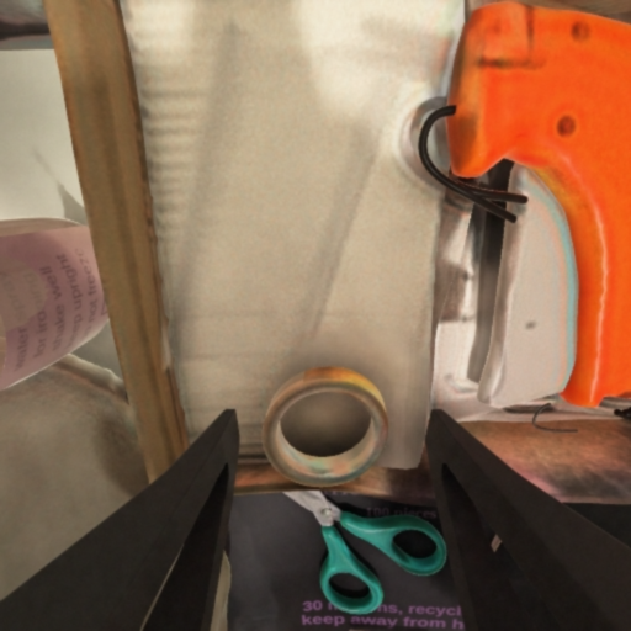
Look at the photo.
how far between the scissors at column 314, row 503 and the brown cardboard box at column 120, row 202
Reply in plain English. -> The actual distance between the scissors at column 314, row 503 and the brown cardboard box at column 120, row 202 is close to 17.2 cm.
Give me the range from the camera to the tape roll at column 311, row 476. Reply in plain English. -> The tape roll at column 311, row 476 lies at roughly 12.2 cm from the camera.
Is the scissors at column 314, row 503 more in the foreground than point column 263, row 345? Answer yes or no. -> No.
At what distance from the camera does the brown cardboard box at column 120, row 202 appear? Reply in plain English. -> Relative to the camera, the brown cardboard box at column 120, row 202 sits at a depth of 10.2 cm.
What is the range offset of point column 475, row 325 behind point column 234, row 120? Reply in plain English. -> Point column 475, row 325 is farther from the camera than point column 234, row 120 by 3.6 cm.
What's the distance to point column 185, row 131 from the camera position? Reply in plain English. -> Point column 185, row 131 has a depth from the camera of 11.0 cm.
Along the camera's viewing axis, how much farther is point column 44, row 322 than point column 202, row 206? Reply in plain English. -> The extra depth of point column 44, row 322 over point column 202, row 206 is 2.5 cm.
